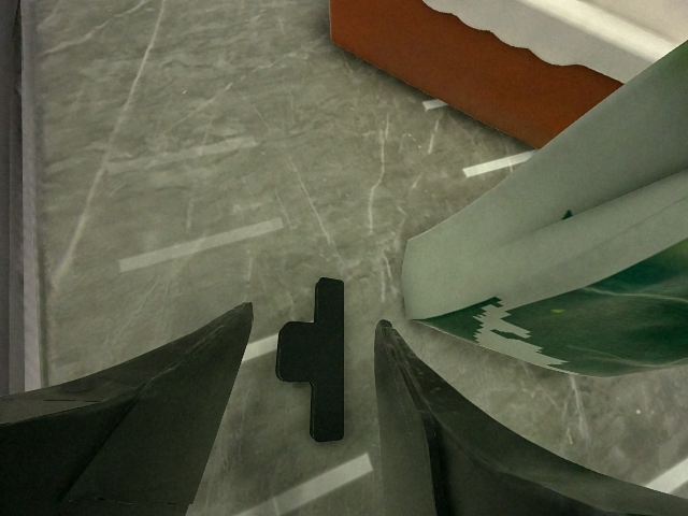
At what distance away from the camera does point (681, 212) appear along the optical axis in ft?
0.229

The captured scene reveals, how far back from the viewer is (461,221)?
172mm

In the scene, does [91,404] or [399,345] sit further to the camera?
[399,345]

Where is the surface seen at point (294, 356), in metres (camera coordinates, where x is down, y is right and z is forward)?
(0.060, -0.031, 0.181)

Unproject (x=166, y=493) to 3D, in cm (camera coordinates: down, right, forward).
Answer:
(6.5, -4.9, 8.1)

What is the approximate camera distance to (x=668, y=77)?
0.261ft

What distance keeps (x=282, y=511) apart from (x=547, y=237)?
0.649ft

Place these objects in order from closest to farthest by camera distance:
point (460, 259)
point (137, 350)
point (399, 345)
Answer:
point (399, 345) → point (460, 259) → point (137, 350)

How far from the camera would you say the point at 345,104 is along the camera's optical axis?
288 mm

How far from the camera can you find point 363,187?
25.4 cm

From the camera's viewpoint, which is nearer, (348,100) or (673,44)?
(673,44)

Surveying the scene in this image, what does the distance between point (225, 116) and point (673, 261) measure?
11.83 inches

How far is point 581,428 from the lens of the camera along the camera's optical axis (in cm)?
20.0

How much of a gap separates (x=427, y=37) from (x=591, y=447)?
13.09 inches

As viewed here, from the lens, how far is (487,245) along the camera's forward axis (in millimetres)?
151

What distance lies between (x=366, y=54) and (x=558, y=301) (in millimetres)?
297

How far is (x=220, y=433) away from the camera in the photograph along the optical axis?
178 millimetres

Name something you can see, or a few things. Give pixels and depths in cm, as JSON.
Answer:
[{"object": "black t-shaped slab", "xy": [317, 361], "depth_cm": 18.7}]
